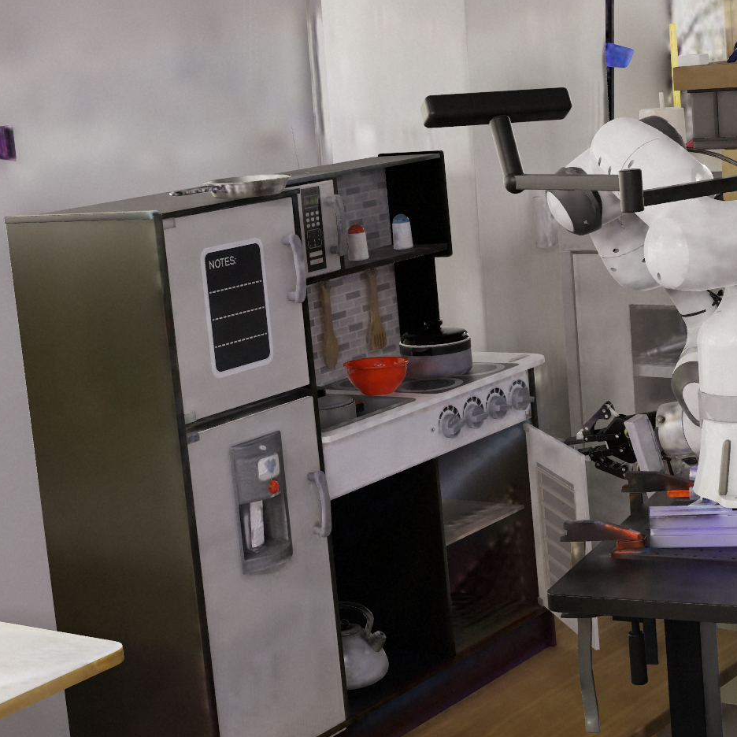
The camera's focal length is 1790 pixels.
What's the distance to the spot at column 95, row 449 from the camera position?
(A) 8.2 ft
(B) 12.2 ft
Answer: (A) 8.2 ft
Which object lies further away from the lens, the spot at column 675, row 198 or the silver frying pan at column 227, row 191?
(A) the silver frying pan at column 227, row 191
(B) the spot at column 675, row 198
Answer: (A) the silver frying pan at column 227, row 191
What's the length of the vector from the black lid at column 416, row 337 to the silver frying pan at column 227, row 191?
(A) 2.1 ft
(B) 3.3 ft
(C) 5.1 ft
Answer: (A) 2.1 ft
Work out which of the spot at column 275, row 353 and the spot at column 494, row 475 is closer to the camera.
(A) the spot at column 275, row 353
(B) the spot at column 494, row 475
Answer: (A) the spot at column 275, row 353
Tell me how far into the scene the red bowl at column 374, row 373 sits, measured from the camera.
(A) 9.5 ft
(B) 19.1 ft
Answer: (A) 9.5 ft
Looking at this photo, is the spot at column 288, row 380 farther from the camera than the black lid at column 416, row 337?
(A) No
(B) Yes
Answer: (A) No
Looking at this photo, is the spot at column 209, row 734 or the spot at column 621, row 495 farther from where the picture was taken?
(A) the spot at column 621, row 495
(B) the spot at column 209, row 734
Answer: (A) the spot at column 621, row 495
What is the true 3D distance from the red bowl at column 374, row 373 to the spot at column 288, row 380?
(A) 1.1 ft
(B) 2.2 ft
Answer: (A) 1.1 ft
